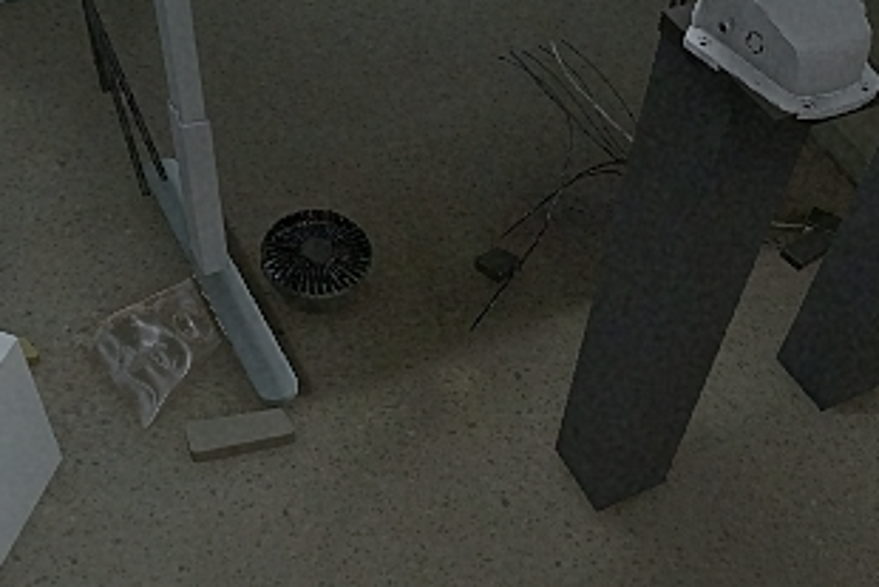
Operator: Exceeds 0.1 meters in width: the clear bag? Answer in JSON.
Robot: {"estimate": true}
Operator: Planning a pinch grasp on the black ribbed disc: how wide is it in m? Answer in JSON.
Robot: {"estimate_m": 0.20}
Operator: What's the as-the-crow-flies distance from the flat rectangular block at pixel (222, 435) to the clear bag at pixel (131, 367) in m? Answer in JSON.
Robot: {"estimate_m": 0.24}
